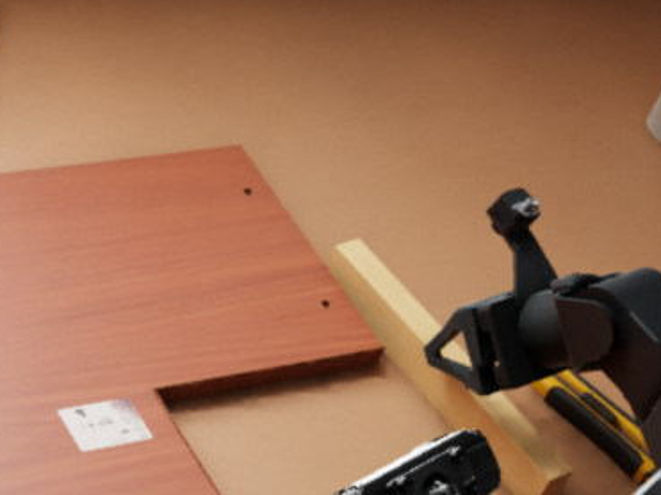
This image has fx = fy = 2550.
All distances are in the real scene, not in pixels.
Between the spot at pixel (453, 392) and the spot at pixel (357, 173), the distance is 1 foot.
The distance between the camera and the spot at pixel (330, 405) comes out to 6 feet.
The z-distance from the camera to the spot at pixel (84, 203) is 6 feet.
